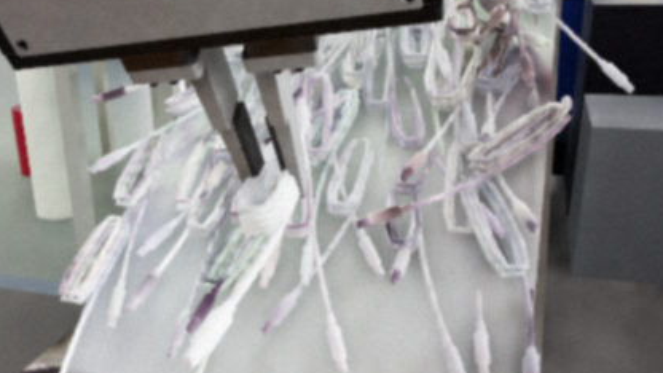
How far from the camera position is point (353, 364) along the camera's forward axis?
1.368 ft

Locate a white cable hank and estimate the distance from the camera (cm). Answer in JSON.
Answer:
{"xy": [255, 208], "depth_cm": 29.4}

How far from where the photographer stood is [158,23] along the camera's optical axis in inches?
9.83

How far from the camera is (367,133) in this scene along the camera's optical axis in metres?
0.510

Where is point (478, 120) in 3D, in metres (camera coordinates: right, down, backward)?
(0.092, -0.041, -0.500)

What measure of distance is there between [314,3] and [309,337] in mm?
237

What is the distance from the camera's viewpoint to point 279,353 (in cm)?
42.8

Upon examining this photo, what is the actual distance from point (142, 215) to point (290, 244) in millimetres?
109

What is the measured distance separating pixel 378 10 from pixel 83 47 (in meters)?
0.101

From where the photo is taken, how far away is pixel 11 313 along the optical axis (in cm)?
93.8

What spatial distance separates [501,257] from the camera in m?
0.411

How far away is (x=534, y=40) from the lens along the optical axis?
19.87 inches

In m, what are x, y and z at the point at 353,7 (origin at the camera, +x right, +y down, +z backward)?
(0.006, -0.054, -0.239)

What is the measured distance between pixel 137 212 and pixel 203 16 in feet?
0.923

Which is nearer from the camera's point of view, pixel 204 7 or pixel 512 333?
pixel 204 7

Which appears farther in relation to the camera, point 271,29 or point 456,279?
point 456,279

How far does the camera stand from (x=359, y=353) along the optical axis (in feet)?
1.377
